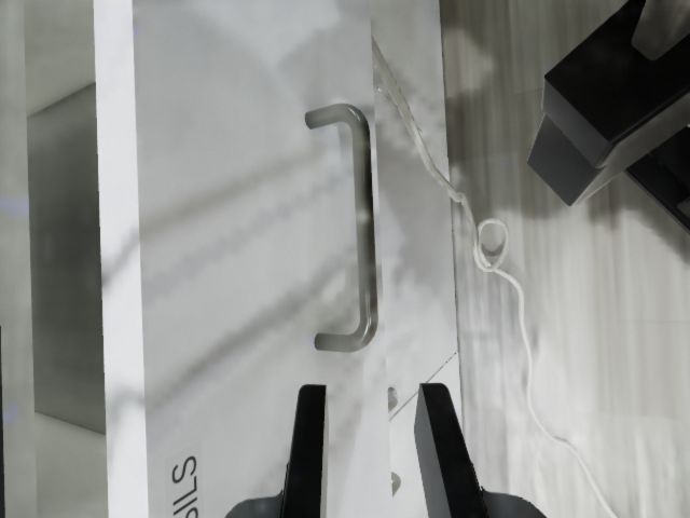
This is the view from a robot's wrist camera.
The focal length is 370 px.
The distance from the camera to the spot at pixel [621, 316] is 0.674 metres.
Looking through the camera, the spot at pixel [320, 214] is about 0.174 metres away.
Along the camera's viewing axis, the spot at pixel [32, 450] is 0.156 metres out.
